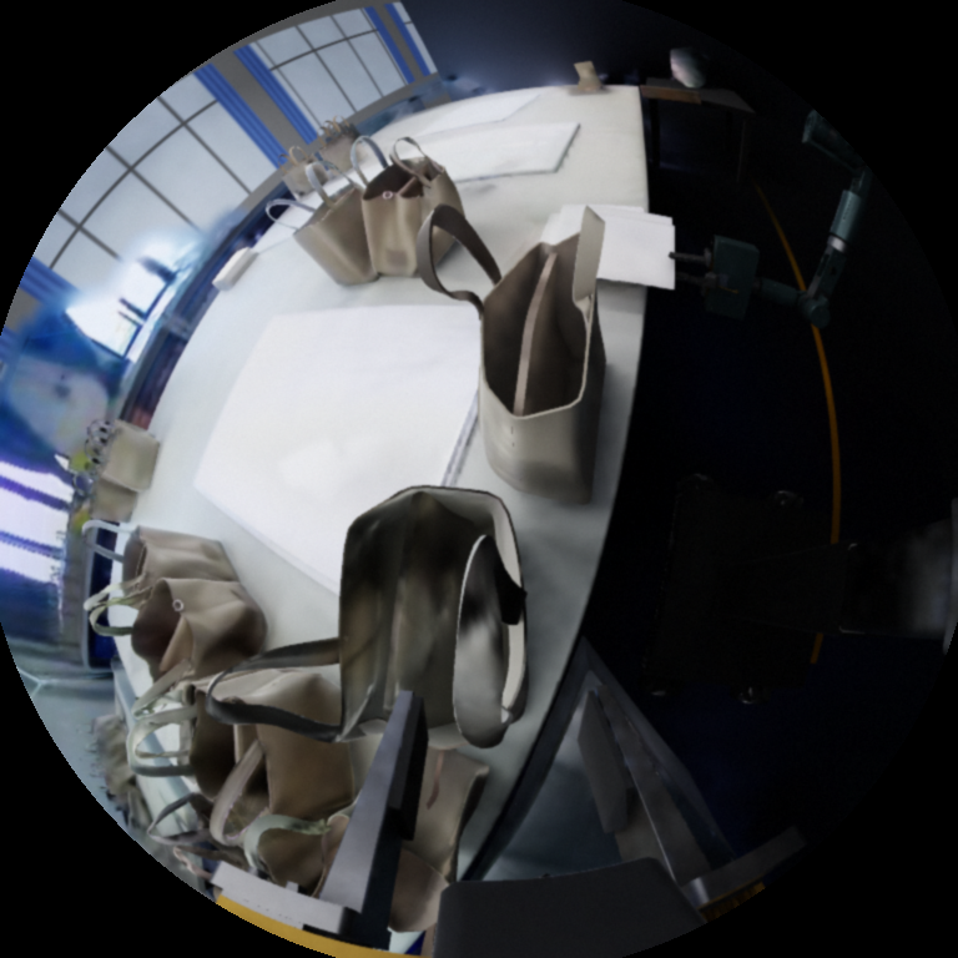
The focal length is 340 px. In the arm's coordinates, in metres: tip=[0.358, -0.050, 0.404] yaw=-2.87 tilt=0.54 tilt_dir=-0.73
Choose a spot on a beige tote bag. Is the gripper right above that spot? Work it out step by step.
Beige tote bag: at (448, 638)
Where the gripper would land: (570, 613)
Gap right in the image ~ -0.136 m
Gap up in the image ~ -0.020 m
Image right, in the arm's axes = (cos(yaw), sin(yaw)) = (cos(-2.87), sin(-2.87)) = (-0.963, -0.268)
Image up, in the arm's axes = (-sin(yaw), cos(yaw)) = (0.268, -0.963)
Move = gap right * image right + gap up * image up = -0.136 * (-0.963, -0.268) + (-0.020) * (0.268, -0.963) = (0.126, 0.056) m
Goal = tip + move = (0.358, -0.050) + (0.126, 0.056) = (0.484, 0.006) m
Length of the move = sqrt(0.126**2 + 0.056**2) = 0.138 m
Lined up (within 0.02 m)? 0.138 >= 0.02, so no
